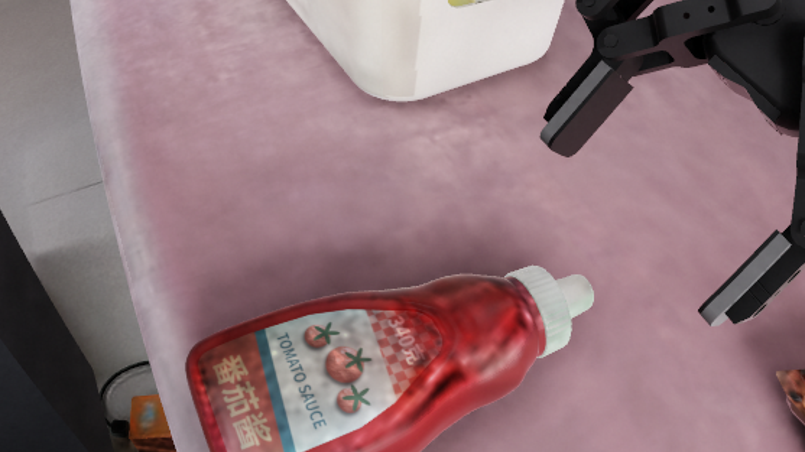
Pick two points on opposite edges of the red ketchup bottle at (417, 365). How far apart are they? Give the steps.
Actual span ≈ 14.0 cm
Edges: (205, 436), (543, 324)
Apparent span = √((543 - 205)² + (436 - 324)²) = 356 px
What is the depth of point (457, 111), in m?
0.423
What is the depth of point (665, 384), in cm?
30.4
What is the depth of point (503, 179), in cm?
38.7
